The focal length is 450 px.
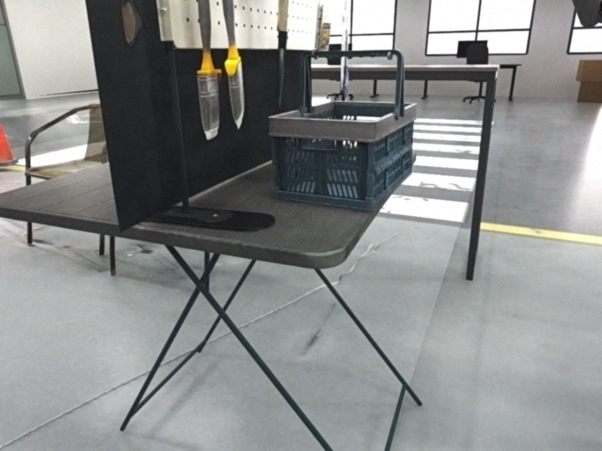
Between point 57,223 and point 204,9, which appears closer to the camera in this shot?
point 204,9

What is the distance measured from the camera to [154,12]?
2.251ft

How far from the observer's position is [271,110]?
43.79 inches

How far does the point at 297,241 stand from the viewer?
0.65 meters

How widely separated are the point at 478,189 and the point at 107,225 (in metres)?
1.60

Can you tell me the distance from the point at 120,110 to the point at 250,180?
0.36m

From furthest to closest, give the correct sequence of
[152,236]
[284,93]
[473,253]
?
1. [473,253]
2. [284,93]
3. [152,236]

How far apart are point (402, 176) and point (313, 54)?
0.30 m

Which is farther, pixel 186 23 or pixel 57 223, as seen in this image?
pixel 57 223

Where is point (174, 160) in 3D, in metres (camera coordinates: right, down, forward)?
(-0.222, -0.114, 0.791)

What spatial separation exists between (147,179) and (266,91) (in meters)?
0.46

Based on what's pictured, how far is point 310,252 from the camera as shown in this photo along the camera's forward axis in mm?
613

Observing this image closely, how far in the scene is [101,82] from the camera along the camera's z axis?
60.3 centimetres

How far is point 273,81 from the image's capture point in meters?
1.10

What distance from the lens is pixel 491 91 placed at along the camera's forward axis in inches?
69.95

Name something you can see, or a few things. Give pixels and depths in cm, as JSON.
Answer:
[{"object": "small clear pack", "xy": [320, 44], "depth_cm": 93.9}, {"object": "blue basket", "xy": [360, 180], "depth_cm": 75.6}, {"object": "garden trowel", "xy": [281, 44], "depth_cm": 80.8}]

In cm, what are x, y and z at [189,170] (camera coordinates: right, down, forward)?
(-20.8, -10.3, 83.8)

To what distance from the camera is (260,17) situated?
2.877 ft
